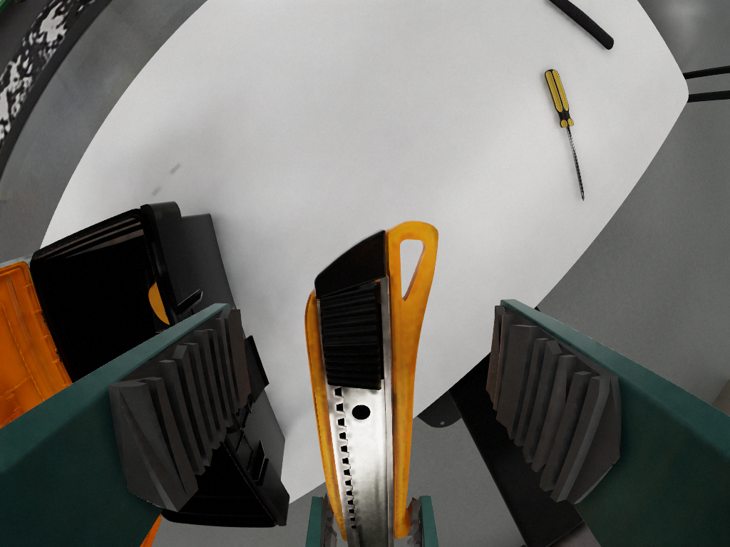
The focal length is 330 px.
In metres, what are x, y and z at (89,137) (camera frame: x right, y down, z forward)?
(-1.128, -0.559, 0.921)

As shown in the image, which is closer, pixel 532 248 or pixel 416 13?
pixel 416 13

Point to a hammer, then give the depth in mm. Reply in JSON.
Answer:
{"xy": [583, 23], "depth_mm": 292}

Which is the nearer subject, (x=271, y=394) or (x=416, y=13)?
(x=416, y=13)

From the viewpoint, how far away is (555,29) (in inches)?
12.16

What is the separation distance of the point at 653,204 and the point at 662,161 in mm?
249

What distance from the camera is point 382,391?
91 millimetres

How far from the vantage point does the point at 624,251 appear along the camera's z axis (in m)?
1.223

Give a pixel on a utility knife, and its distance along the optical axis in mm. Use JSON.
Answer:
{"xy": [355, 425], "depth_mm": 92}

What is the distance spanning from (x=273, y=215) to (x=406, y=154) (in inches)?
6.42

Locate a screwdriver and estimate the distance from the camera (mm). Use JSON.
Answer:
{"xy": [557, 97], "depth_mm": 322}

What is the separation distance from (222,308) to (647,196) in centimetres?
184.4

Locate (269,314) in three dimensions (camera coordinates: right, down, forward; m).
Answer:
(-0.115, 0.049, 0.379)

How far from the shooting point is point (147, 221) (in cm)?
20.3

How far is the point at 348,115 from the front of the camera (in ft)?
1.081

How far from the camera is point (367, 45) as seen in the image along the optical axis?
0.309 metres

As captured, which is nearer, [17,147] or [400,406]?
[400,406]

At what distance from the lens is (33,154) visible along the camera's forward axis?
890mm

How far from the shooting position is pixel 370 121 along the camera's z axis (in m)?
0.333

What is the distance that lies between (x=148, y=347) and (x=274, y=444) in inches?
15.57
